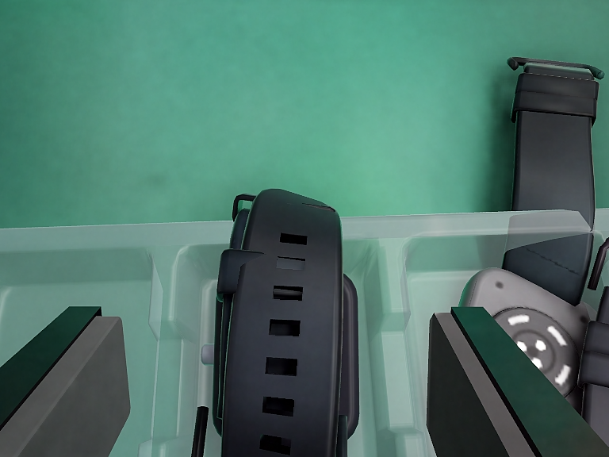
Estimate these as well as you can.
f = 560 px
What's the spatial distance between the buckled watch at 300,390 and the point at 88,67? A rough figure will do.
about 15 centimeters
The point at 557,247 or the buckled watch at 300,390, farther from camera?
the point at 557,247
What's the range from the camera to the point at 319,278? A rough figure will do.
about 10 centimeters
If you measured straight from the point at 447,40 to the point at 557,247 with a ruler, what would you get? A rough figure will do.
about 9 centimeters
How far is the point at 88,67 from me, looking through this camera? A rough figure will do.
about 19 centimeters
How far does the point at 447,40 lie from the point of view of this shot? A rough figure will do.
about 20 centimeters
